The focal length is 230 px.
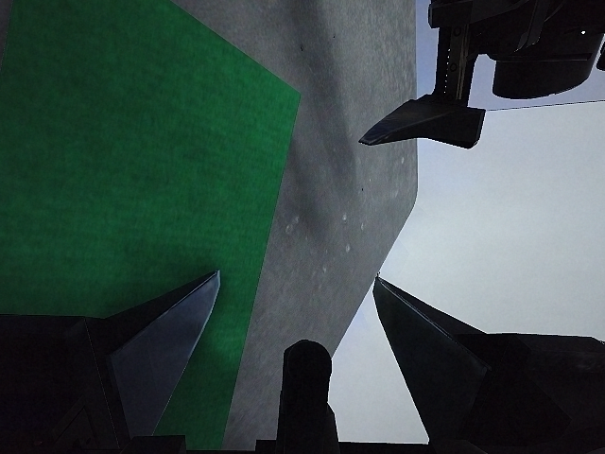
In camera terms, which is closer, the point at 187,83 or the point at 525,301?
the point at 187,83

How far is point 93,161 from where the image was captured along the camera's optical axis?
0.316 ft

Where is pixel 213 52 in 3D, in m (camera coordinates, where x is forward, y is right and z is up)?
(0.113, -0.043, 0.084)

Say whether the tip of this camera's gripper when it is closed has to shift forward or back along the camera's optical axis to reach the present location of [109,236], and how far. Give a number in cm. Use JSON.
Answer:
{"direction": "back", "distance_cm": 3.0}

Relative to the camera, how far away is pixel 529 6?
0.420ft

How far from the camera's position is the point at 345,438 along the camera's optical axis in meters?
0.407

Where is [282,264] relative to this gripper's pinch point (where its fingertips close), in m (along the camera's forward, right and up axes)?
(0.187, -0.025, -0.019)

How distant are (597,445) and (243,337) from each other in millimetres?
140

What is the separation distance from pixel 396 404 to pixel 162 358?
48.3 centimetres

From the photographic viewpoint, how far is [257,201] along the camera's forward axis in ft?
0.449

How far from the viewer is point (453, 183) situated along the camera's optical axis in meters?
0.778

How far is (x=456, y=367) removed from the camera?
0.239 ft

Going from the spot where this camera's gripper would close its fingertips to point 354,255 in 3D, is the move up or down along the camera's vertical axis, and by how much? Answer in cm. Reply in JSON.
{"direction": "down", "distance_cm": 2.9}

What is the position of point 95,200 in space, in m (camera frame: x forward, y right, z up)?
(0.099, -0.087, 0.011)

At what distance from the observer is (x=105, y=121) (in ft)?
0.317

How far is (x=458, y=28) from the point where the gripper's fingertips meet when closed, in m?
0.186

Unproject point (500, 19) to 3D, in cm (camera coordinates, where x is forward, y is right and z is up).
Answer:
(14.1, 11.9, 12.5)

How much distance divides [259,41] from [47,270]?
0.809 ft

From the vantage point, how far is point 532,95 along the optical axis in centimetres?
19.4

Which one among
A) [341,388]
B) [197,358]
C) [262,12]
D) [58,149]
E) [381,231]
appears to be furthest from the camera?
[381,231]

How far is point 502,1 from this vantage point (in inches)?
4.92

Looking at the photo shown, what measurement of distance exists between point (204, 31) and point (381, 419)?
1.819 ft

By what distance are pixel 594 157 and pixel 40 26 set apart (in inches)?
43.66

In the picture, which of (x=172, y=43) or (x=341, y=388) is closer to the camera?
(x=172, y=43)

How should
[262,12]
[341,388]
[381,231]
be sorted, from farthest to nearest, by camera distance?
[381,231]
[341,388]
[262,12]

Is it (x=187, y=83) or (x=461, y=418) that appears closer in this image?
(x=461, y=418)

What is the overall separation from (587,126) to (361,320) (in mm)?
999
